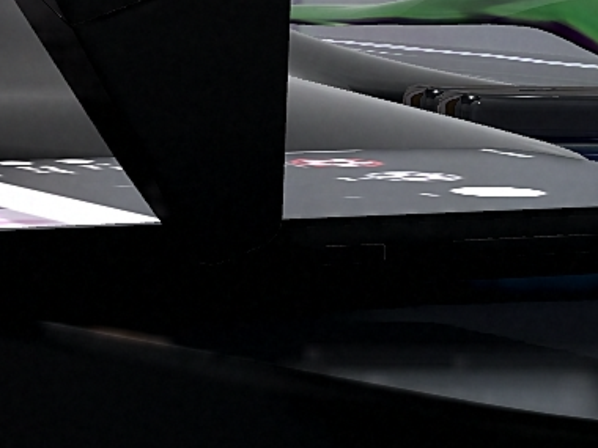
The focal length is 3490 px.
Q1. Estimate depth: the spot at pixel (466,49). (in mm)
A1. About 1132 mm.

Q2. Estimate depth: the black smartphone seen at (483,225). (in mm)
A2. About 411 mm.

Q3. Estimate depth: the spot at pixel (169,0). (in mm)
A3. About 373 mm.

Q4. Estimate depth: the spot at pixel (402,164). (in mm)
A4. About 466 mm.

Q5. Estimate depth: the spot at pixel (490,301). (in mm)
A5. About 411 mm.

